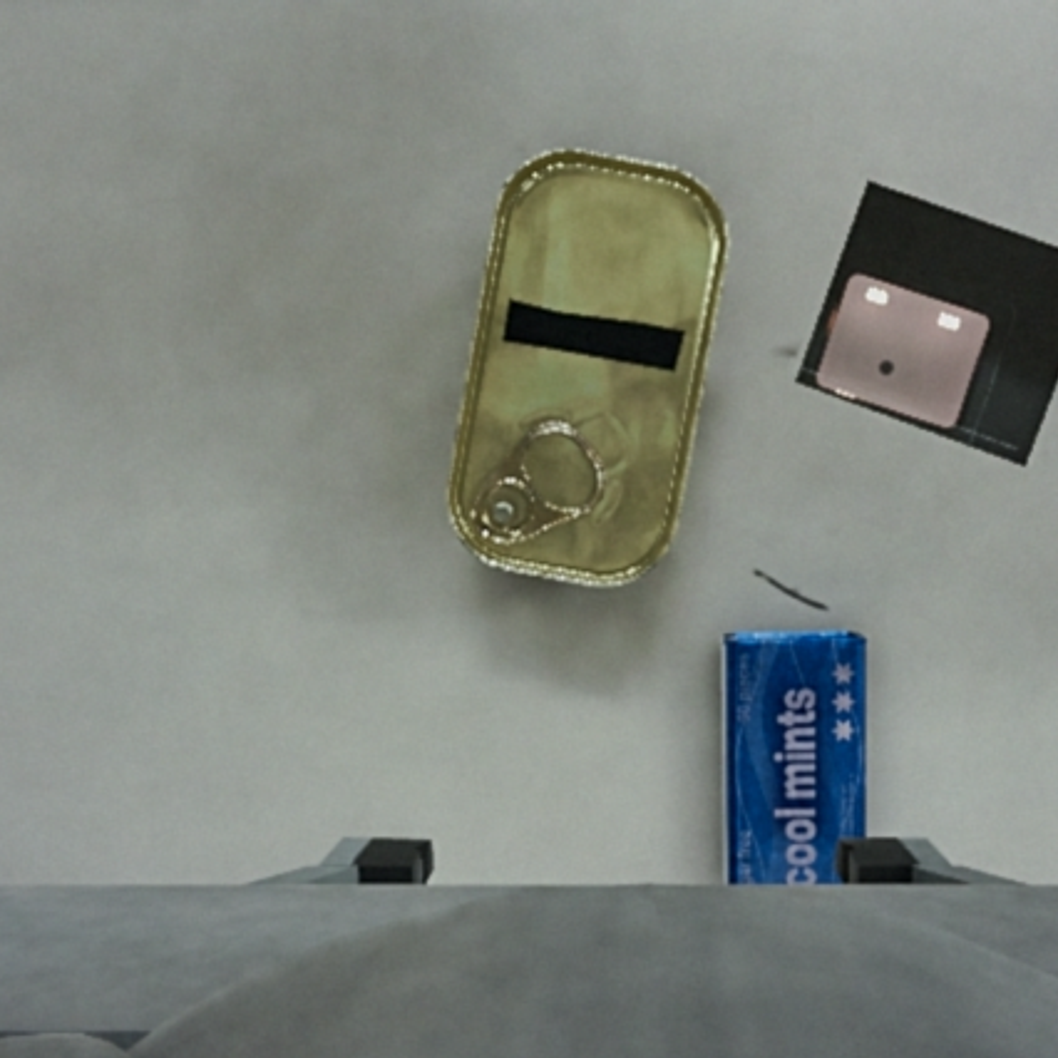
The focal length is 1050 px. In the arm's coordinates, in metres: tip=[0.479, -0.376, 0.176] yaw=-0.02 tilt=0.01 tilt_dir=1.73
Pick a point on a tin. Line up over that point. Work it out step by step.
Tin: pixel (614, 396)
Going straight down, the gripper lands at: (632, 731)
Error right in the picture: about -0.005 m
Error up in the picture: about 0.090 m
Picture right, in the arm's axes = (cos(yaw), sin(yaw)) = (cos(-0.02), sin(-0.02)) = (1.000, -0.020)
Picture up, in the arm's axes = (-sin(yaw), cos(yaw)) = (0.020, 1.000)
Move = error right * picture right + error up * picture up = -0.005 * (1.000, -0.020) + 0.090 * (0.020, 1.000) = (-0.003, 0.090) m
Target = tip + move = (0.479, -0.376) + (-0.003, 0.090) = (0.476, -0.286) m
Distance to move = sqrt((-0.003)^2 + 0.090^2) = 0.090 m
Lined up before moving (within 0.02 m)? 0.090 >= 0.02, so no
